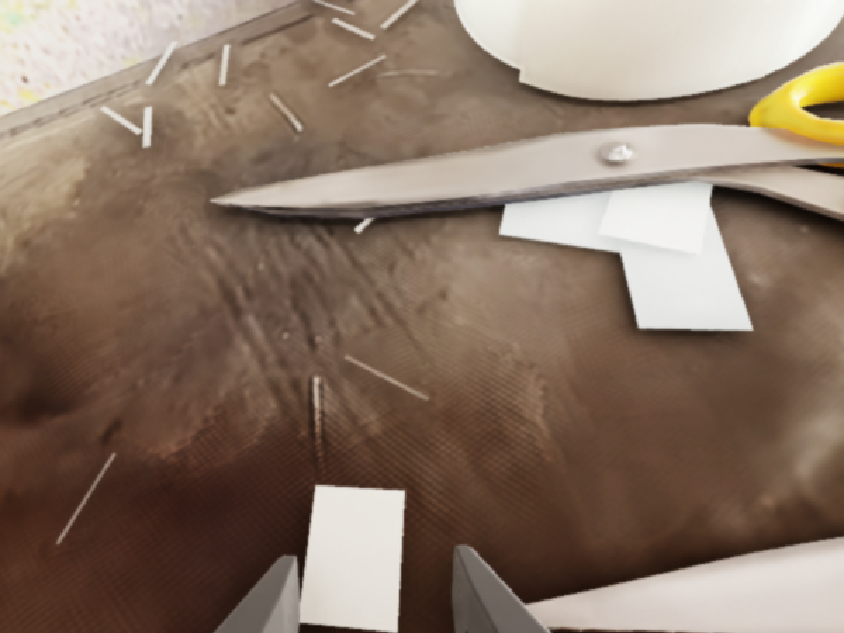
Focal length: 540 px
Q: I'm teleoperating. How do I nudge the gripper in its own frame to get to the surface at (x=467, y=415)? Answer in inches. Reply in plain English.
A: 0.9 inches right, 0.6 inches up and 1.5 inches forward in the gripper frame.
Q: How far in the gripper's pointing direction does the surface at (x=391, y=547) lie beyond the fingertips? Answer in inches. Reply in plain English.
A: Around 0.6 inches forward.
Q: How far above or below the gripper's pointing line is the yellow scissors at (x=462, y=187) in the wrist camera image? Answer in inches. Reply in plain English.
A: Go 2.7 inches up.
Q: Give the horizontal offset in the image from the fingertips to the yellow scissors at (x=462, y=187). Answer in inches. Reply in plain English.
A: 1.0 inches right.
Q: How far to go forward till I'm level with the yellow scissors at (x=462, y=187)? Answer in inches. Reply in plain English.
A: That'd be 3.5 inches.
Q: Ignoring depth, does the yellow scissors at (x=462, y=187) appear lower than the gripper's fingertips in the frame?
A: No.
